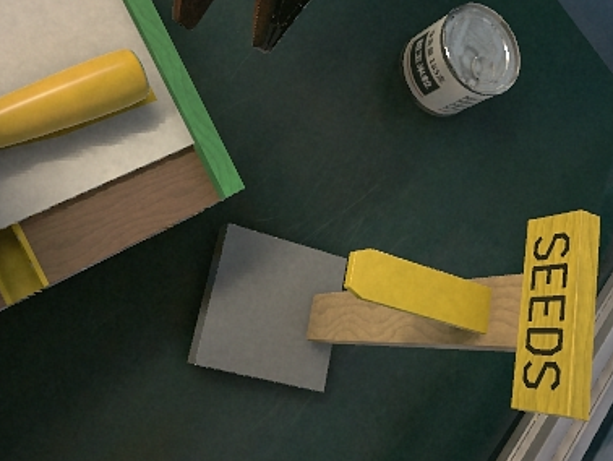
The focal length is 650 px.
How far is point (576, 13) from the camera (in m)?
0.693
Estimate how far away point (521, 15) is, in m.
0.603
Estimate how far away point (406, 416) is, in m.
0.468
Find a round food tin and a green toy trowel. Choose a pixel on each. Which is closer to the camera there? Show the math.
Round food tin: at (440, 81), depth ≈ 49.5 cm
Green toy trowel: at (88, 93), depth ≈ 30.5 cm
Comparison: 30.5 < 49.5
Closer to the camera: green toy trowel
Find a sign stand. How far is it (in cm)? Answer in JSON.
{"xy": [295, 299], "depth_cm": 43.1}
